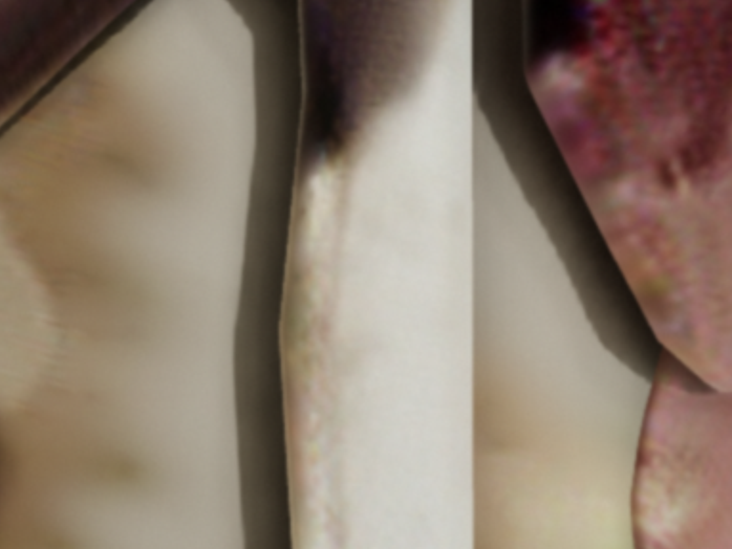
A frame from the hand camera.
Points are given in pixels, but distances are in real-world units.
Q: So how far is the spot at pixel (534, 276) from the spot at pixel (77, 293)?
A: 6.8 cm
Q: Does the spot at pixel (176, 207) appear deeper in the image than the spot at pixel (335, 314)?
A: Yes
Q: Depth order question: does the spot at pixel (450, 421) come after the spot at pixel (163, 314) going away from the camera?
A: No
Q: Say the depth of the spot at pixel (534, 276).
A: 14.8 cm
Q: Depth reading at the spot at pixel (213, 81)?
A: 14.5 cm
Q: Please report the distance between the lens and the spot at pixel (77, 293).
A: 14.5 cm
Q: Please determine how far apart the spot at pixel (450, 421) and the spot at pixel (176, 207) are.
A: 5.3 cm
